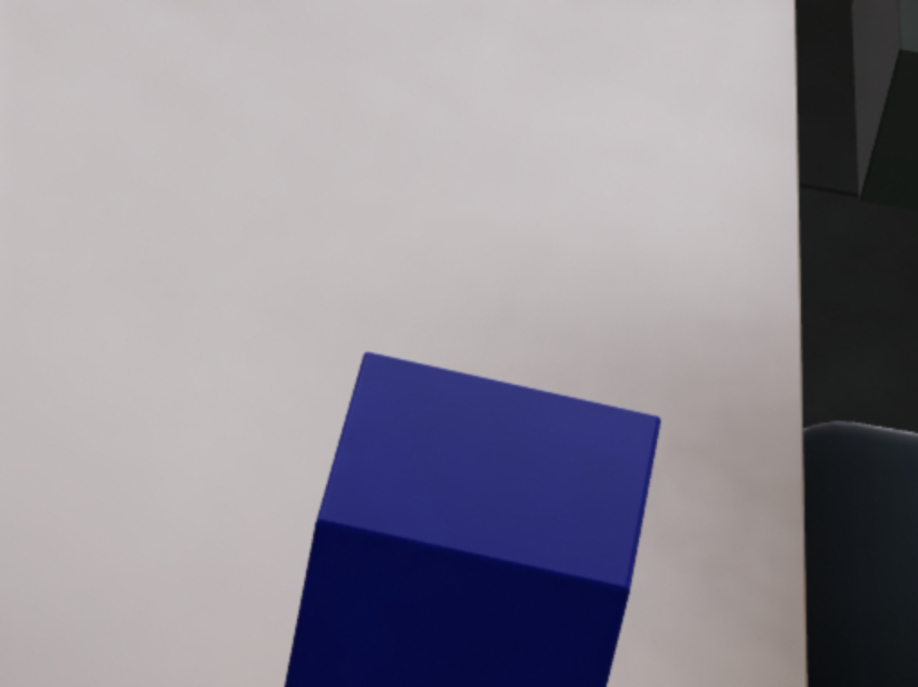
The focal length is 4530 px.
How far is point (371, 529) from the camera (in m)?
0.84
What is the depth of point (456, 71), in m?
1.22
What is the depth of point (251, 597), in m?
1.02
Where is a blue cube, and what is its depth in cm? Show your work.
Pixel: (530, 533)
Edges: (309, 555), (622, 625)
Span in pixels = √((622 - 309)² + (625 - 555)²) = 321 px
Actual span ≈ 6.0 cm
Distance = focal length × actual span / span in pixels = 4530 × 6.0 / 321 = 84.7 cm
